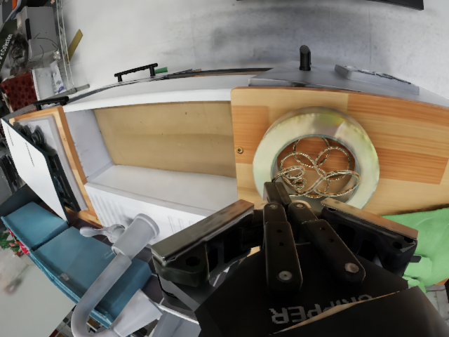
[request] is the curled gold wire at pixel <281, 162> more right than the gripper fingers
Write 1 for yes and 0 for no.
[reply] 1
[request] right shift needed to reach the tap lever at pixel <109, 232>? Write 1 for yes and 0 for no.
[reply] 0
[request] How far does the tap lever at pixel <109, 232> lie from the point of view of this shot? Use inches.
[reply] About 12.6 inches from the camera.
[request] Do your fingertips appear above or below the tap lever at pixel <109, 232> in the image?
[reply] The fingertips appear above the tap lever at pixel <109, 232> in the image.
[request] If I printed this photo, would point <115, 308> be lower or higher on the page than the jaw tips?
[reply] Point <115, 308> is lower in the photo.
